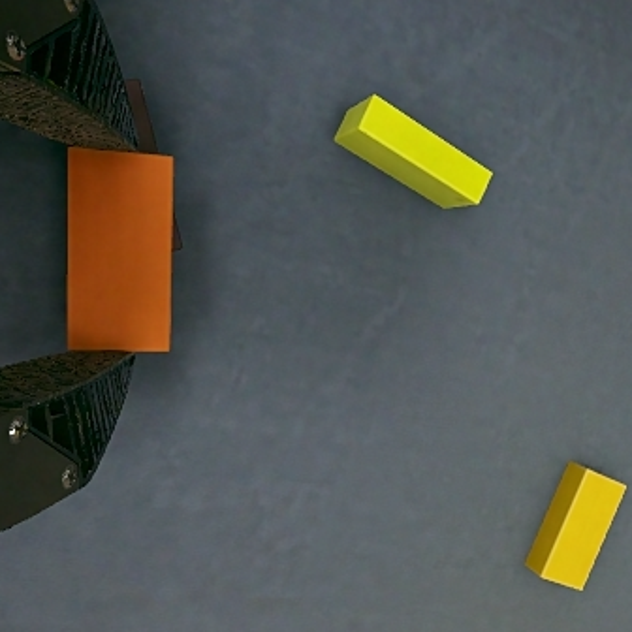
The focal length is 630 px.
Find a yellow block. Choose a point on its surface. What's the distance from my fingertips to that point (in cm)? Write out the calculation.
Where the fingertips would meet: pixel (129, 253), depth ≈ 19.7 cm
Yellow block: pixel (442, 173), depth ≈ 24.0 cm
Ahead = object depth - fingertip depth = 24.0 - 19.7 = 4.3 cm
Right of the fingertips ≈ 10.5 cm
Down from the fingertips ≈ -3.7 cm
Distance = √(ahead² + right² + down²) = √(4.3² + 10.5² + (-3.7)²) = 11.9 cm
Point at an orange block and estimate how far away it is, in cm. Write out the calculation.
Pixel: (108, 241)
Edges: (120, 150), (120, 351)
Apparent size = 351 - 150 = 201 px
Real size ≈ 5.7 cm
Distance = focal length × real size / apparent size = 630 × 5.7 / 201 = 17.9 cm
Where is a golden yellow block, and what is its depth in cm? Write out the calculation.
Pixel: (572, 518)
Edges: (551, 580), (598, 472)
Apparent size = √((598 - 551)² + (580 - 472)²) = 118 px
Real size ≈ 5.8 cm
Distance = focal length × real size / apparent size = 630 × 5.8 / 118 = 31.0 cm
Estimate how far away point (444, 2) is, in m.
0.261
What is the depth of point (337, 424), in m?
0.270
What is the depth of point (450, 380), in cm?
28.7
